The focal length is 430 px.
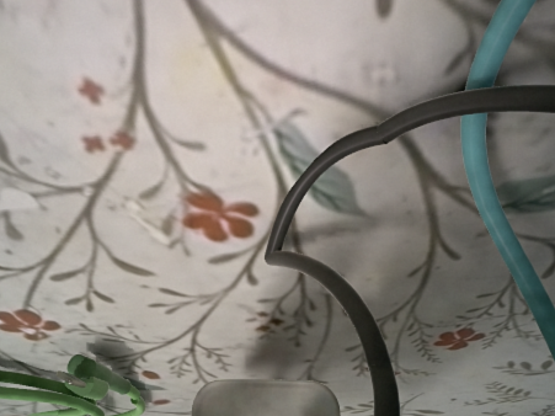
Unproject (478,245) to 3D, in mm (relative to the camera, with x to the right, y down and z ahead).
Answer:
(44, 8, 97)

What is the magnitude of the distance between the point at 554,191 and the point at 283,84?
5.7 cm

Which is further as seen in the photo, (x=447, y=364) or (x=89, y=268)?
(x=447, y=364)

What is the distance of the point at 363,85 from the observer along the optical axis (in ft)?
0.206

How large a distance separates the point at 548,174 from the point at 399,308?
5.4cm

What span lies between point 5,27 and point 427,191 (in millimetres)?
73

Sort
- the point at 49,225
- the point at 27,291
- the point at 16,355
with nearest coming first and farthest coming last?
1. the point at 49,225
2. the point at 27,291
3. the point at 16,355

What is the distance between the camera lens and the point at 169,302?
0.113m

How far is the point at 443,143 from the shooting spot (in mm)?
73

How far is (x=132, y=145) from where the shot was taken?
0.231 feet

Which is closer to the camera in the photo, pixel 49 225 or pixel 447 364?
pixel 49 225

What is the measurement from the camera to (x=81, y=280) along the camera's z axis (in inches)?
4.06

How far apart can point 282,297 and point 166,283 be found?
3.0 cm

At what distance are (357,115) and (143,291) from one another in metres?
0.071

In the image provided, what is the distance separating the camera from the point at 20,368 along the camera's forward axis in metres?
0.147

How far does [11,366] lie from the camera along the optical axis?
0.477 ft

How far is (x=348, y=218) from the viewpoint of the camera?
0.288ft

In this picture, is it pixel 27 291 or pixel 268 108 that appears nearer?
pixel 268 108

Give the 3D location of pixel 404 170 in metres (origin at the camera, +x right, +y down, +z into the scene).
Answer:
(0.022, -0.007, 0.077)

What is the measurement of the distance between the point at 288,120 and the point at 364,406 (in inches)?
6.28

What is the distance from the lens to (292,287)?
0.109 m

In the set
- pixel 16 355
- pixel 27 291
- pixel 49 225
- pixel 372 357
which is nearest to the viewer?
pixel 372 357

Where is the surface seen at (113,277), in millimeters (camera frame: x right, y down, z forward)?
(-40, 17, 103)
